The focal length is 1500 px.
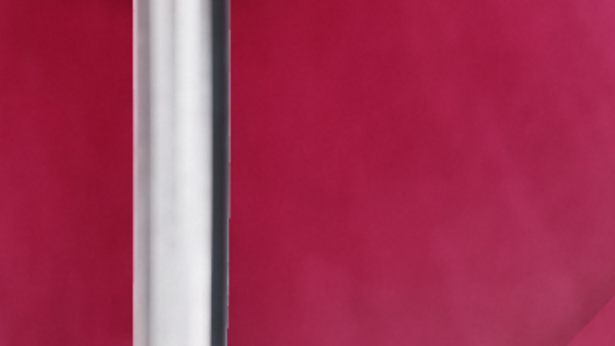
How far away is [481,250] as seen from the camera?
0.565 ft

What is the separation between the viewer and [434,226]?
0.179 m

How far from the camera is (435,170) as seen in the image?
183 millimetres

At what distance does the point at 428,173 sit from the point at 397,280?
0.014 m

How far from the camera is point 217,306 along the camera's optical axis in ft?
0.362

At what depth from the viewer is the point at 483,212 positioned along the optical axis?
0.174 metres

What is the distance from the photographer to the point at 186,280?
10.9 centimetres

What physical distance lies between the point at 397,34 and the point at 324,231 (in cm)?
3.0

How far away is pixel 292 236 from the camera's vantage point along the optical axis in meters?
0.190

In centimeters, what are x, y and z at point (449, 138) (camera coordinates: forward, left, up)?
(18.3, -1.7, 0.4)

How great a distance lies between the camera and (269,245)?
190 millimetres

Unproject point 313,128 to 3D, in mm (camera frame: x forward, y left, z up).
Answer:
(200, -1, 6)

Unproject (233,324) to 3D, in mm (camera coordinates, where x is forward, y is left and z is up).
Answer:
(184, 9, -18)

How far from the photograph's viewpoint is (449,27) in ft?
0.624
